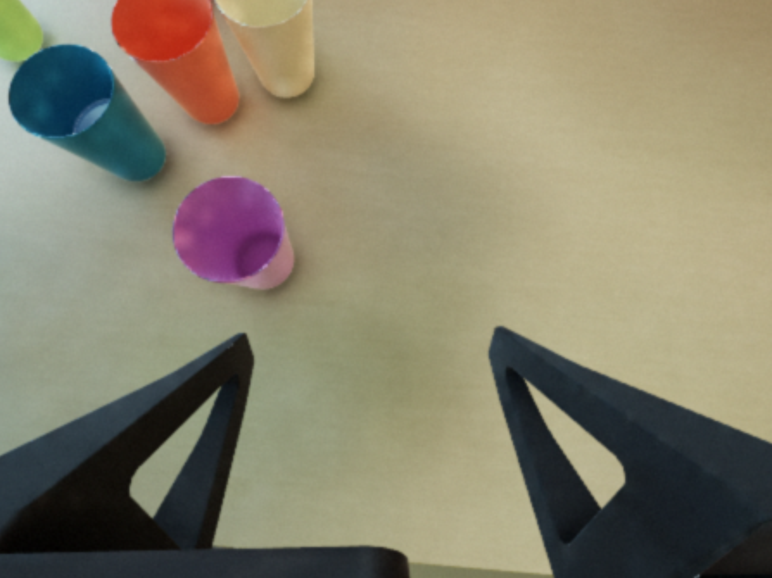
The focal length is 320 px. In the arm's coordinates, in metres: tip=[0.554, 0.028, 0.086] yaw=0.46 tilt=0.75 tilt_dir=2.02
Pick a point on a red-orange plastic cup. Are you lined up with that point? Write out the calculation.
Red-orange plastic cup: at (185, 50)
Where the gripper would land if lowered straight down: (367, 346)
Error right in the picture: about -0.164 m
Error up in the picture: about 0.278 m
Picture right, in the arm's axes = (cos(yaw), sin(yaw)) = (cos(0.46), sin(0.46)) = (0.896, 0.444)
Picture up, in the arm's axes = (-sin(yaw), cos(yaw)) = (-0.444, 0.896)
Move = error right * picture right + error up * picture up = -0.164 * (0.896, 0.444) + 0.278 * (-0.444, 0.896) = (-0.270, 0.176) m
Target = tip + move = (0.554, 0.028) + (-0.270, 0.176) = (0.284, 0.204) m
Length of the move = sqrt((-0.270)^2 + 0.176^2) = 0.322 m
Lined up (within 0.02 m)? 0.322 >= 0.02, so no
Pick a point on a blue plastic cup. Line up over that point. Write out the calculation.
Blue plastic cup: at (97, 130)
Where the gripper would land if lowered straight down: (367, 346)
Error right in the picture: about -0.196 m
Error up in the picture: about 0.163 m
Picture right, in the arm's axes = (cos(yaw), sin(yaw)) = (cos(0.46), sin(0.46)) = (0.896, 0.444)
Picture up, in the arm's axes = (-sin(yaw), cos(yaw)) = (-0.444, 0.896)
Move = error right * picture right + error up * picture up = -0.196 * (0.896, 0.444) + 0.163 * (-0.444, 0.896) = (-0.248, 0.059) m
Target = tip + move = (0.554, 0.028) + (-0.248, 0.059) = (0.306, 0.087) m
Length of the move = sqrt((-0.248)^2 + 0.059^2) = 0.255 m
Lined up before moving (within 0.02 m)? 0.255 >= 0.02, so no
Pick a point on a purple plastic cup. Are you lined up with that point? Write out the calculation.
Purple plastic cup: at (244, 228)
Where the gripper would land if lowered straight down: (367, 346)
Error right in the picture: about -0.109 m
Error up in the picture: about 0.107 m
Picture right, in the arm's axes = (cos(yaw), sin(yaw)) = (cos(0.46), sin(0.46)) = (0.896, 0.444)
Picture up, in the arm's axes = (-sin(yaw), cos(yaw)) = (-0.444, 0.896)
Move = error right * picture right + error up * picture up = -0.109 * (0.896, 0.444) + 0.107 * (-0.444, 0.896) = (-0.145, 0.047) m
Target = tip + move = (0.554, 0.028) + (-0.145, 0.047) = (0.409, 0.075) m
Length of the move = sqrt((-0.145)^2 + 0.047^2) = 0.152 m
Lined up (within 0.02 m)? 0.152 >= 0.02, so no
